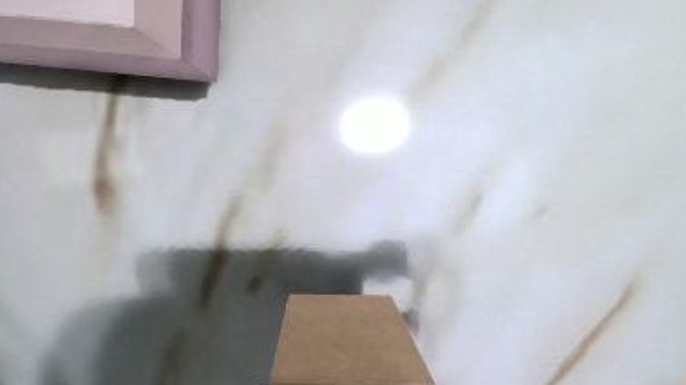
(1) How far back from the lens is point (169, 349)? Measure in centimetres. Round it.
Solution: 16 cm
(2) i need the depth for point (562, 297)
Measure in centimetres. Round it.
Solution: 17 cm
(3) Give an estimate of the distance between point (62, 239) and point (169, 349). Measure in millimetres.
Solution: 83 mm
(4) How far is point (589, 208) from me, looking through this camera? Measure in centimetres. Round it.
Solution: 17 cm
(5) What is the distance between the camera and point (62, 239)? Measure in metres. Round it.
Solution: 0.15 m
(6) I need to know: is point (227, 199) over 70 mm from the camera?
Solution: yes
